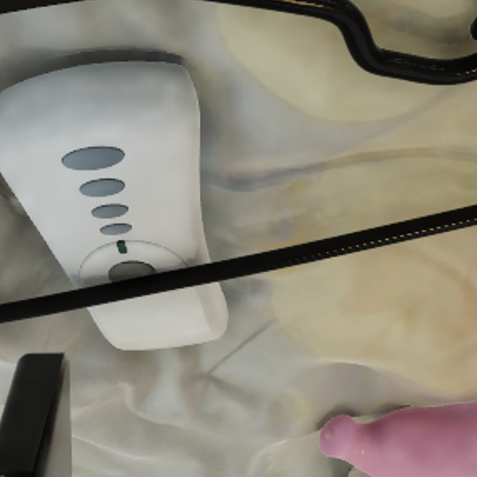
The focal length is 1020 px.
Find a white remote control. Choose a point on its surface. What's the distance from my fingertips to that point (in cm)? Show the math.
Where the fingertips would meet: at (329, 368), depth ≈ 17.2 cm
White remote control: at (89, 174), depth ≈ 29.0 cm
Forward = object depth − fingertip depth = 29.0 − 17.2 = 11.8 cm
Right of the fingertips ≈ -5.3 cm
Down from the fingertips ≈ -3.9 cm
Straight-line distance = √(forward² + right² + down²) = √(11.8² + (-5.3)² + (-3.9)²) = 13.5 cm
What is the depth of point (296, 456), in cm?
48.7
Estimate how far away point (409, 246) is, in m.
0.353
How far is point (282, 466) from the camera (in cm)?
48.7
